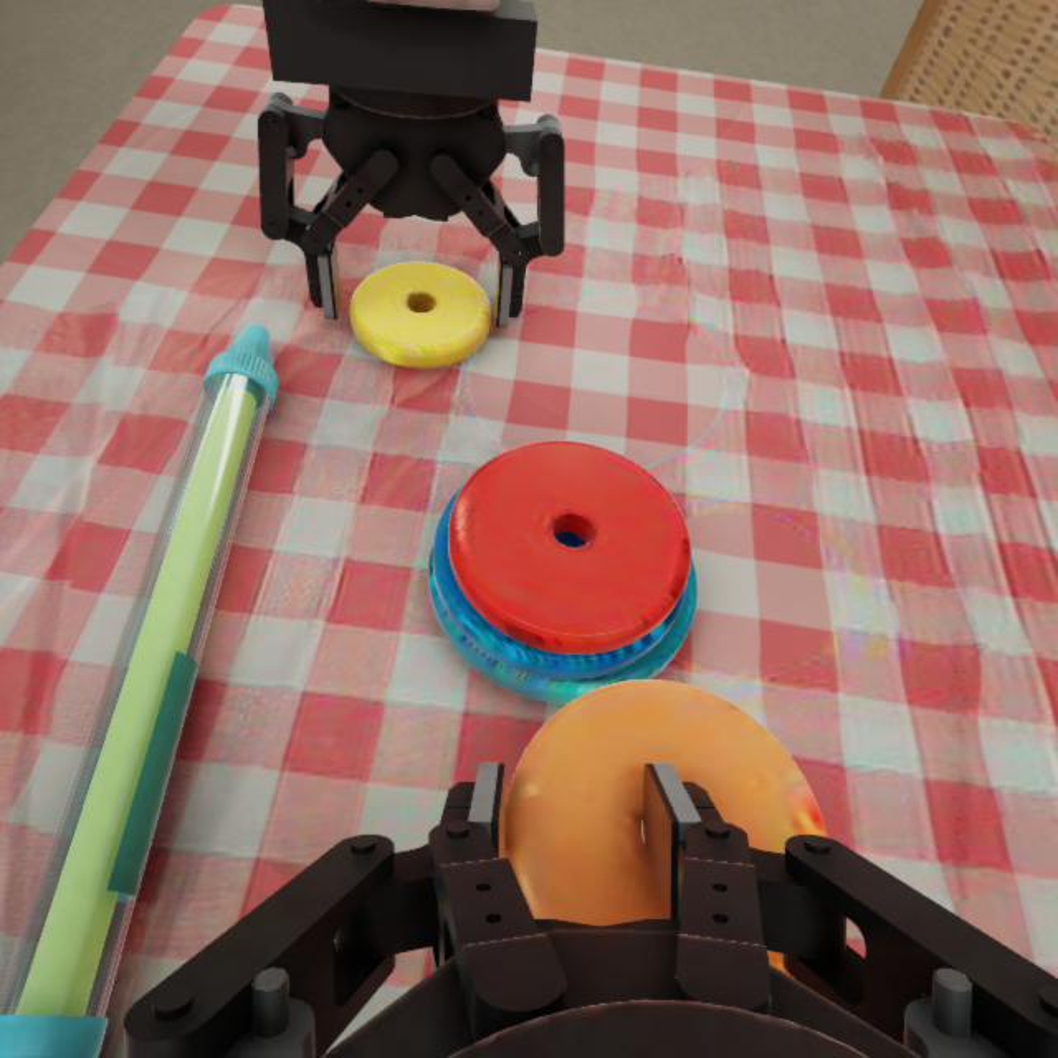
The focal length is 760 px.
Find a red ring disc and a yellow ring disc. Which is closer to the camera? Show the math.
Red ring disc: pixel (607, 609), depth: about 28.5 cm
Yellow ring disc: pixel (410, 321), depth: about 40.8 cm
Comparison: 28.5 < 40.8
Closer to the camera: red ring disc
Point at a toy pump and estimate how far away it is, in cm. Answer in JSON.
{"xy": [194, 559], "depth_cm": 29.7}
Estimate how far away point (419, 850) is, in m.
0.158
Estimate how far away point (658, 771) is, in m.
0.190
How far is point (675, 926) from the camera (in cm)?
12.6
